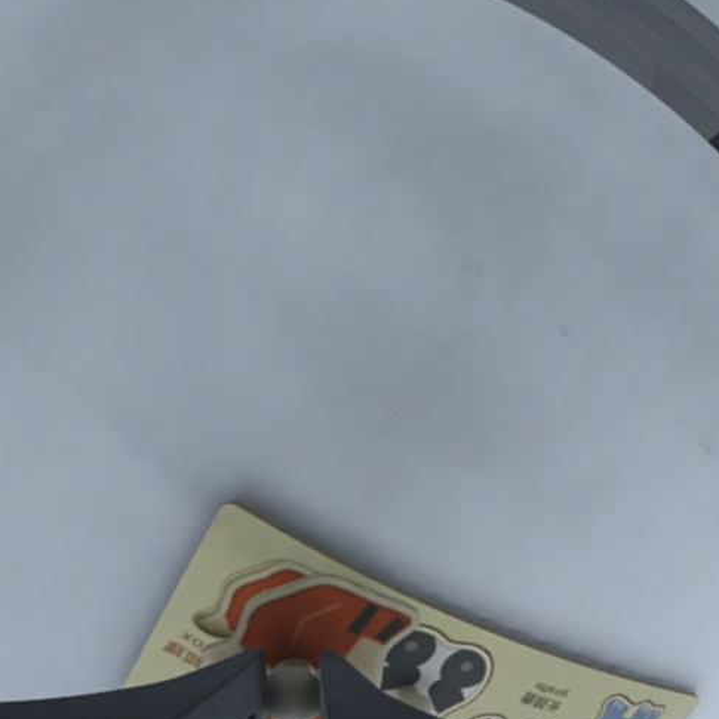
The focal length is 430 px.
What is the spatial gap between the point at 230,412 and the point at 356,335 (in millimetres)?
41

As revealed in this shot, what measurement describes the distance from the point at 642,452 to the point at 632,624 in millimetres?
65

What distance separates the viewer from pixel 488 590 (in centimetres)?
11.5

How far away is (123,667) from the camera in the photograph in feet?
0.341

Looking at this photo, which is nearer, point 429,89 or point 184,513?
point 184,513

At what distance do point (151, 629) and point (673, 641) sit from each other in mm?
195

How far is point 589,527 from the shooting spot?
0.391ft

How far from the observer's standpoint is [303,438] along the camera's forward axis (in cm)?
11.7

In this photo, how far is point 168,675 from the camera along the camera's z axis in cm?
10.0

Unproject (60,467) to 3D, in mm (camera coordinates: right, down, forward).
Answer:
(-94, 34, 111)

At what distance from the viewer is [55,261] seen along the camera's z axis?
0.388 ft

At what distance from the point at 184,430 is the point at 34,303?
71mm

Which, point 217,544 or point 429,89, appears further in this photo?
point 429,89

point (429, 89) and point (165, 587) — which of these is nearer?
point (165, 587)

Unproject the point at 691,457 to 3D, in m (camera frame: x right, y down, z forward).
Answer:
(0.123, 0.034, 0.124)

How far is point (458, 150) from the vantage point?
0.429 ft

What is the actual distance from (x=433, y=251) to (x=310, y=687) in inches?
4.53

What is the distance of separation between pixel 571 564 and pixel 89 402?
160 mm

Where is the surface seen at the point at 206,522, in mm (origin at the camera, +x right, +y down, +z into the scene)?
(-43, 47, 113)

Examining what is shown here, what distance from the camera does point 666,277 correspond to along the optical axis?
0.431ft

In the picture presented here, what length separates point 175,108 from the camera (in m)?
0.127
